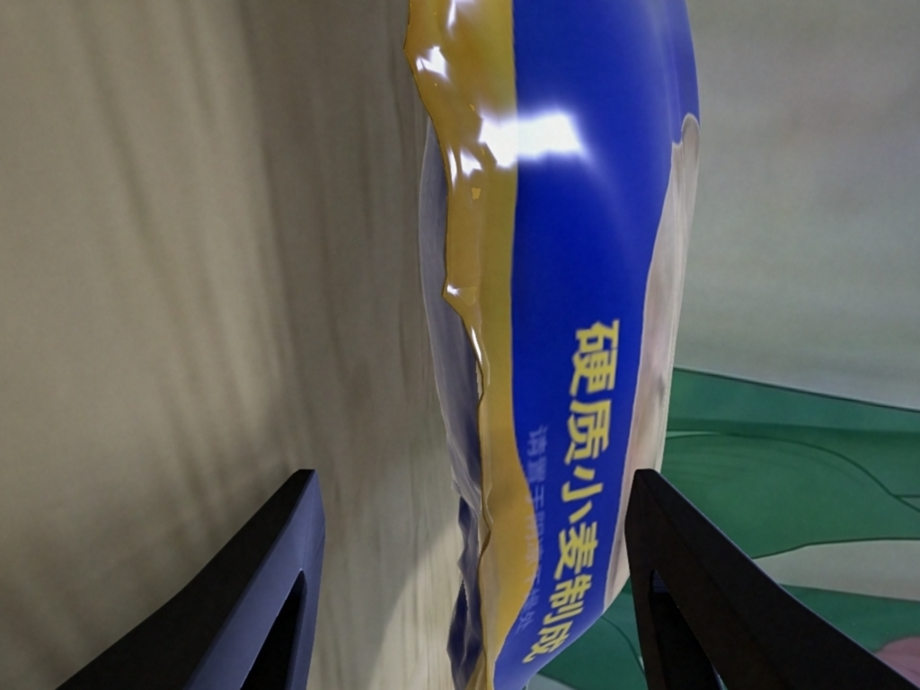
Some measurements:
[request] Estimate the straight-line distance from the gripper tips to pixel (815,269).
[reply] 15.6 inches
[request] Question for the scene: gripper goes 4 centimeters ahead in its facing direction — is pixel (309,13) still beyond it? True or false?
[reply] false
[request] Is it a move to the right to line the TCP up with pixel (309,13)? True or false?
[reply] false
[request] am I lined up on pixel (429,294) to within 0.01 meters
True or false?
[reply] false
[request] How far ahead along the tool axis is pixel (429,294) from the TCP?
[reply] 1.2 inches
